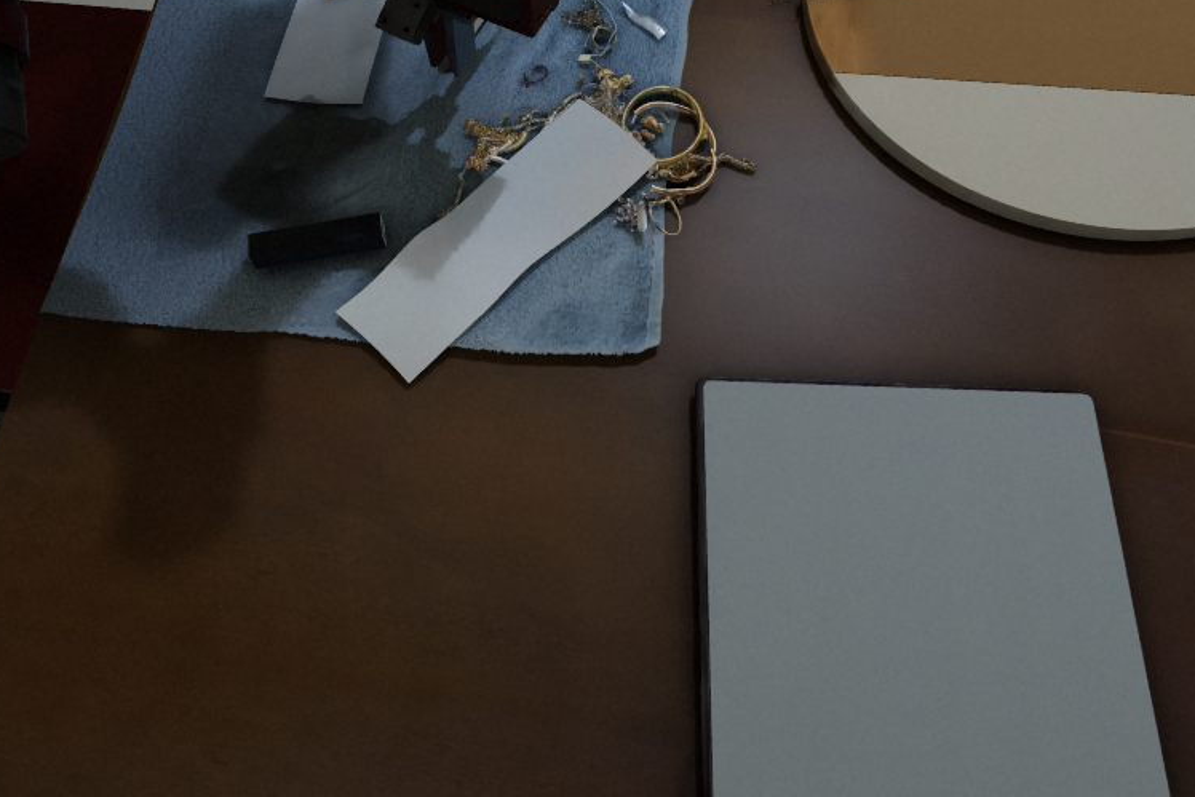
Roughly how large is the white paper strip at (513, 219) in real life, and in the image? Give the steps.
Actual size ~ 22.7 cm
Edges: (373, 344), (619, 126)
Apparent size = sqrt((619 - 373)**2 + (344 - 126)**2) = 329 px
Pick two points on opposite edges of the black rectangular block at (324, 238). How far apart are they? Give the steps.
Actual size ~ 9.3 cm
Edges: (247, 252), (384, 229)
Apparent size = sqrt((384 - 247)**2 + (252 - 229)**2) = 139 px
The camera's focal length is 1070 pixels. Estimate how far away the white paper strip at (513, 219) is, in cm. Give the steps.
Distance = focal length * actual size / apparent size = 1070 * 22.7 / 329 = 73.8 cm
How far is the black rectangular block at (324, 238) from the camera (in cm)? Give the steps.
Distance = focal length * actual size / apparent size = 1070 * 9.3 / 139 = 71.6 cm
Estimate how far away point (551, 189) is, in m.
0.73
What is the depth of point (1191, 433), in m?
0.62
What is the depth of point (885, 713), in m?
0.56
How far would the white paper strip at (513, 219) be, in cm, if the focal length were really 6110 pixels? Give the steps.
Distance = focal length * actual size / apparent size = 6110 * 22.7 / 329 = 421.6 cm
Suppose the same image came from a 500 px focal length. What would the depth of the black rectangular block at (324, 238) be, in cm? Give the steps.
Distance = focal length * actual size / apparent size = 500 * 9.3 / 139 = 33.5 cm
